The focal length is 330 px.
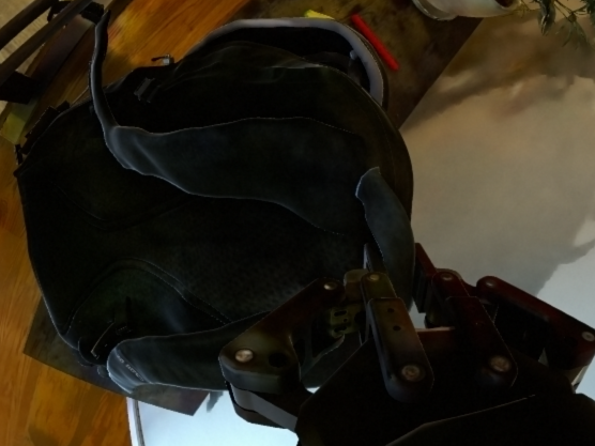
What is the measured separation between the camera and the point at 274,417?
82 mm

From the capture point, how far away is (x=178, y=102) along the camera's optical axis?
265mm

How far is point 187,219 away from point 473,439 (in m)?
0.29

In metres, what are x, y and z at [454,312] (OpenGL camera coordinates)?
(0.051, -0.029, -0.096)

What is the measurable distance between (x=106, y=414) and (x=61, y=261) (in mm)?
1405

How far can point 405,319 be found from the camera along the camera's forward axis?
0.303 ft

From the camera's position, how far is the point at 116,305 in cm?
33.1

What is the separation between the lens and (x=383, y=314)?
9.5cm

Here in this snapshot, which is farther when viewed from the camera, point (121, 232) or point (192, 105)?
point (121, 232)

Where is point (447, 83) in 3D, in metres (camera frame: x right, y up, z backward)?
(0.307, 0.300, -0.595)

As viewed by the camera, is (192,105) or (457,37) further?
(457,37)

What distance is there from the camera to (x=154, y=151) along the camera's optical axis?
219mm

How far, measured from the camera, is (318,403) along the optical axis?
0.07 meters

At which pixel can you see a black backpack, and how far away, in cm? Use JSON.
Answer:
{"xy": [237, 131], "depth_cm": 18.5}

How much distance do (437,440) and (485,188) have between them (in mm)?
447

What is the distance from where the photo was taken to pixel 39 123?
30.1 cm

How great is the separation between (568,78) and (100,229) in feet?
2.36

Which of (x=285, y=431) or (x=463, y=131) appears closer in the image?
(x=285, y=431)
